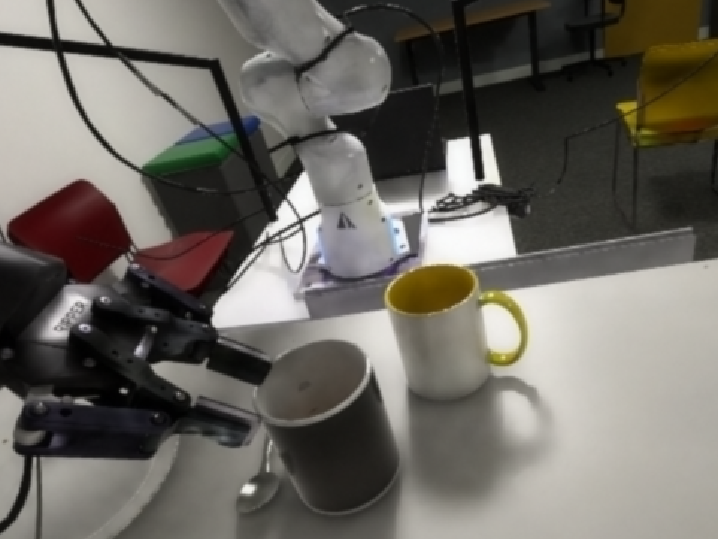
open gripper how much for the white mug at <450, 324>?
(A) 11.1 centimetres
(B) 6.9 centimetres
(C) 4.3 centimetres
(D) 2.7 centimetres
A
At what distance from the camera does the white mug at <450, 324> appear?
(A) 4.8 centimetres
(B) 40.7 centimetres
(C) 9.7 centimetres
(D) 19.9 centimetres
B
